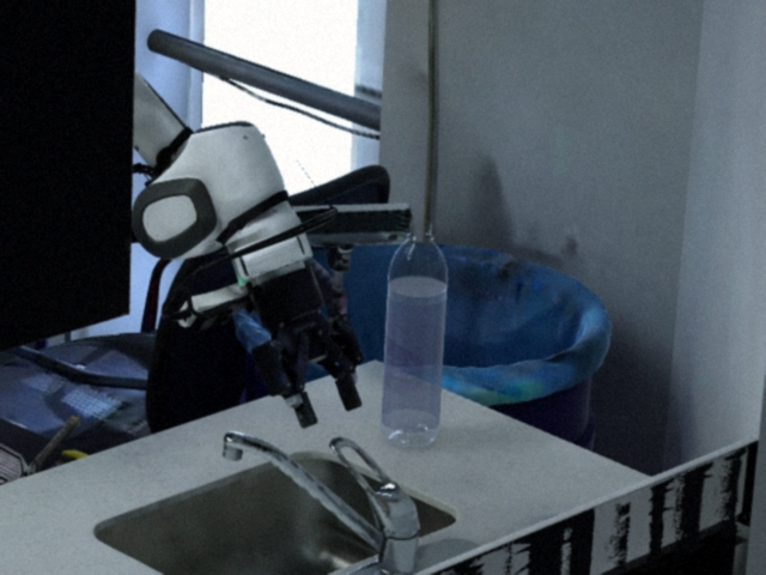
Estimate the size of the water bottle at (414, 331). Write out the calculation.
Physical span: about 28.5 cm
Edges: (409, 445), (420, 219)
Span in pixels = sqrt((420 - 409)^2 + (445 - 219)^2) = 226 px
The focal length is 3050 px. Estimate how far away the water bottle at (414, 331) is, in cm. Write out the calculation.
Distance from the camera = focal length * physical span / span in pixels = 3050 * 28.5 / 226 = 384.6 cm
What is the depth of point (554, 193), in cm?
455.0
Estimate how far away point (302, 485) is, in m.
3.375
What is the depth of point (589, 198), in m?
4.502
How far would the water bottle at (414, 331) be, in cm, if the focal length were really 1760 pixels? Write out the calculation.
Distance from the camera = focal length * physical span / span in pixels = 1760 * 28.5 / 226 = 221.9 cm
